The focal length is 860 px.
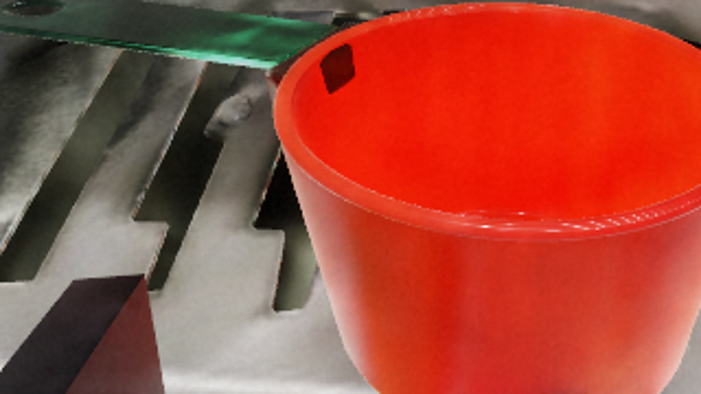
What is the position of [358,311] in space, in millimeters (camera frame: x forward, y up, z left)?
(104, -14, -1)

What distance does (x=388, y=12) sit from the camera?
0.569ft

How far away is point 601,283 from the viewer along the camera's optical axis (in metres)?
0.09

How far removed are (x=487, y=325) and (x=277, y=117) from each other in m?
0.03

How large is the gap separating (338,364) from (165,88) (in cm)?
6.7

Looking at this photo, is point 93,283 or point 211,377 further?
point 211,377

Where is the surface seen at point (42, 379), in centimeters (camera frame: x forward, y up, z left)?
(7.0, -1.4, 2.3)

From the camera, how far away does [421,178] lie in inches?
5.41

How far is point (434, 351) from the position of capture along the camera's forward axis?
0.322 ft

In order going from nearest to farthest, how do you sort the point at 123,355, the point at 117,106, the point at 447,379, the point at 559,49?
the point at 123,355
the point at 447,379
the point at 559,49
the point at 117,106

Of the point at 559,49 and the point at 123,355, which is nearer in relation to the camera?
the point at 123,355

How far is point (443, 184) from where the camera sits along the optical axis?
0.14 m

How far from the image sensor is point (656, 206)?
83 mm

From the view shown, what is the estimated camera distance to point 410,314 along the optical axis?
0.314ft

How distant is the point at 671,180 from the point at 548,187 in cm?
2.3

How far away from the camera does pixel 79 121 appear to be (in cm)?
17.7

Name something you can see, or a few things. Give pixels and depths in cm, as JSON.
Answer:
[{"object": "red measuring cup", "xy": [485, 191], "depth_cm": 14.1}]

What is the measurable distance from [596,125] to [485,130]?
18mm
